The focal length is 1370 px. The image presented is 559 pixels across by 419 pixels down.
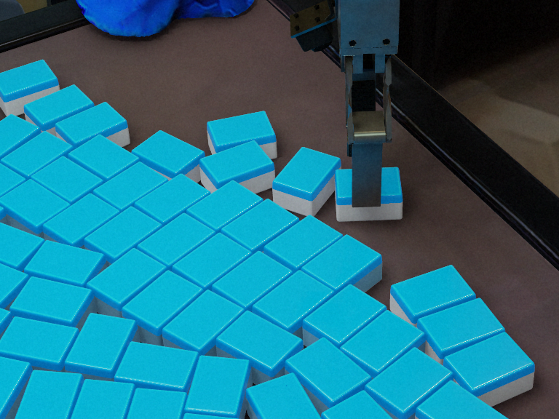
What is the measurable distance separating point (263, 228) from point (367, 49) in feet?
0.56

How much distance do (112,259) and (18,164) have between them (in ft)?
0.47

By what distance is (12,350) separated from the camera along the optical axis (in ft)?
3.10

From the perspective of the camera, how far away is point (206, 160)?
3.598ft

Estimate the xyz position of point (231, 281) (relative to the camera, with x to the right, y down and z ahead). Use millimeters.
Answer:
(-35, 52, 988)

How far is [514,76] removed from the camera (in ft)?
7.71

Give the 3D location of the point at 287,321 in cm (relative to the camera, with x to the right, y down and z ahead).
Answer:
(0.6, 7.9, 95.6)

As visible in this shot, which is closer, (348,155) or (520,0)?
(348,155)

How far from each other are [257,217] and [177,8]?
1.048ft

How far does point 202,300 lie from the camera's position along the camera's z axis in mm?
975

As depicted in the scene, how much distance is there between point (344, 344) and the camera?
0.94m

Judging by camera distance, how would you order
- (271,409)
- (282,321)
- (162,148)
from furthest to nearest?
(162,148)
(282,321)
(271,409)

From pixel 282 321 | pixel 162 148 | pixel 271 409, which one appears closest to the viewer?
pixel 271 409

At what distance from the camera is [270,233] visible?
1026 millimetres

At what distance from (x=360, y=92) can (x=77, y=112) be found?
25.9 cm

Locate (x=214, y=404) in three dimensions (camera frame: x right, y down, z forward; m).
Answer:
(-0.043, 0.128, 0.901)

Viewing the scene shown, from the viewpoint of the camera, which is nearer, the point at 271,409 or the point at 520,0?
the point at 271,409

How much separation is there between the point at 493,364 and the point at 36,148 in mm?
426

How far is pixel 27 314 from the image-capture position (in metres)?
0.97

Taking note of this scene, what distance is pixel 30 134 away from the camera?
113.4 cm

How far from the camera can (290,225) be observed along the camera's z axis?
1034 mm

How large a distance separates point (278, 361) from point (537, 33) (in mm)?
1615

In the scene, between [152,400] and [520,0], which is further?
[520,0]
